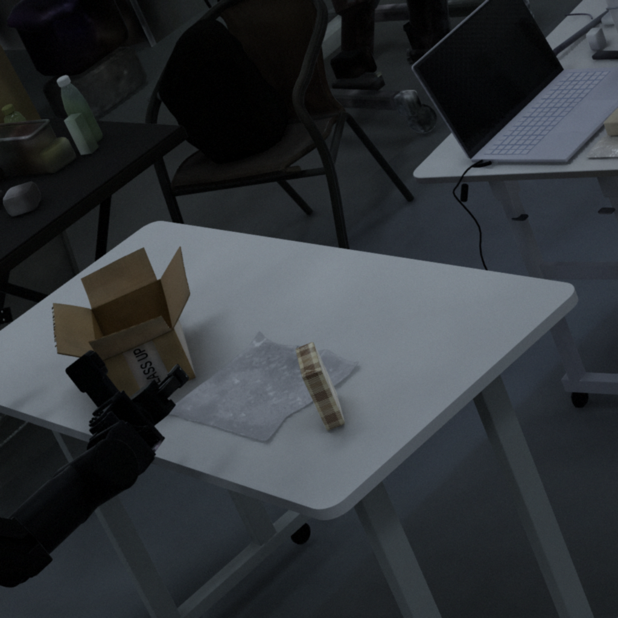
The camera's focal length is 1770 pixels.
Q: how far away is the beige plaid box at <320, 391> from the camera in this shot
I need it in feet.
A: The depth is 8.8 ft.
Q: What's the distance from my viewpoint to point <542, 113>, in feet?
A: Approximately 12.0 ft.
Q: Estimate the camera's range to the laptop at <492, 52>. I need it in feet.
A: Looks like 12.1 ft.
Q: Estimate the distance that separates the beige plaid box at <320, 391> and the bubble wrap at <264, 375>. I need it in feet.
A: About 0.9 ft, straight-line.
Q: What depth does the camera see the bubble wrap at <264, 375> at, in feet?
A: I'd say 9.6 ft.
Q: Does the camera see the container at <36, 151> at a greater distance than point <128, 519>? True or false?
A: True
